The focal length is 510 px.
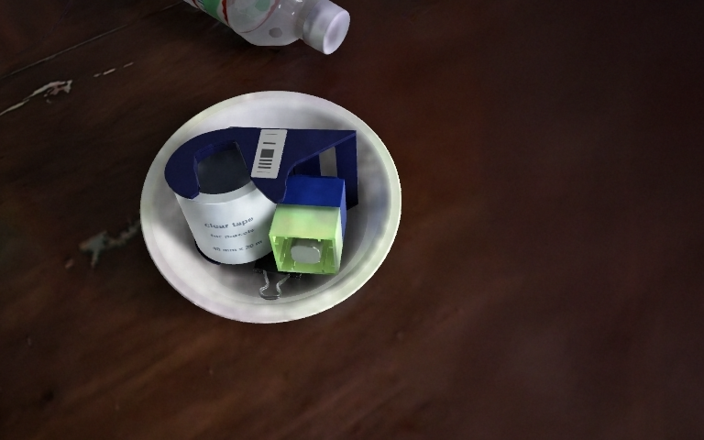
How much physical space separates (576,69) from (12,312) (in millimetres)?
383

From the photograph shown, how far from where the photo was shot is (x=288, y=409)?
0.26m

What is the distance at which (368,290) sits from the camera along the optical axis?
0.28 m

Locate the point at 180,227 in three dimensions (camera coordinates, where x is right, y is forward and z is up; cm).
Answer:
(-9.4, 27.8, -0.4)

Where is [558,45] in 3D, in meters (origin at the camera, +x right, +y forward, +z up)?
(0.149, 0.366, 0.126)

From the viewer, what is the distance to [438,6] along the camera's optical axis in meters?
0.38

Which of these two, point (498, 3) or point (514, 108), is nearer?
point (514, 108)

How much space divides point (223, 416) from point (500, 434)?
140 mm

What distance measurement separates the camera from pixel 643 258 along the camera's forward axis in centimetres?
29.9

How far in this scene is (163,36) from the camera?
0.36m

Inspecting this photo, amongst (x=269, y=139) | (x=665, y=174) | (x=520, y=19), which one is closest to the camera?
(x=269, y=139)

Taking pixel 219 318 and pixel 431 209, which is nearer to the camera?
pixel 219 318

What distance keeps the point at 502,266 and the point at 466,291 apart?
0.03m

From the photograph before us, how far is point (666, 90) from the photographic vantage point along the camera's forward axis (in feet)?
1.15

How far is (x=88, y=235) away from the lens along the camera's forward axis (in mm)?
293

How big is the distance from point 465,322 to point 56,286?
0.741 ft

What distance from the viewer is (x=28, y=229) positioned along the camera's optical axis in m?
0.29
